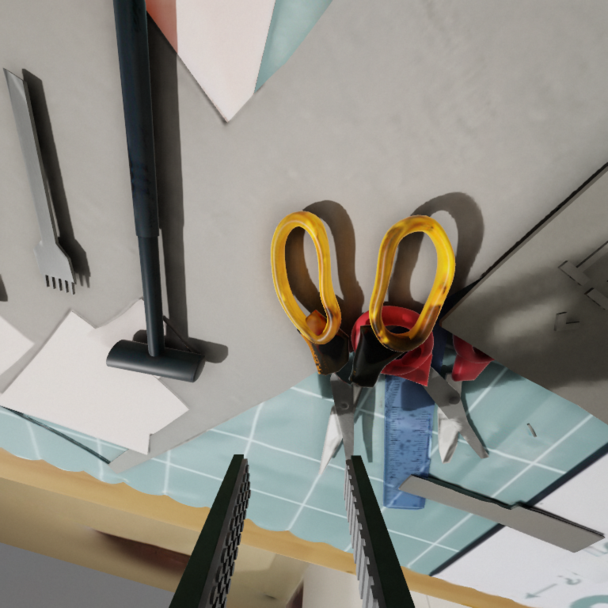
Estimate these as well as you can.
gripper tip distance to the orange-handled scissors near (324,356) ... 59 mm
claw tip to the red-handled scissors near (451,404) distance ... 96 mm
the long grey strip near (522,518) depth from viewpoint ... 156 mm
sensor-to-grey stitching fork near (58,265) distance ... 109 mm
the small black hammer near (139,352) axial distance ahead of gripper ... 28 mm
left-right and up-down from the gripper axis to the small black hammer ... 89 mm to the left, then 51 mm up
gap fingertips the spot at (482,128) ... 166 mm
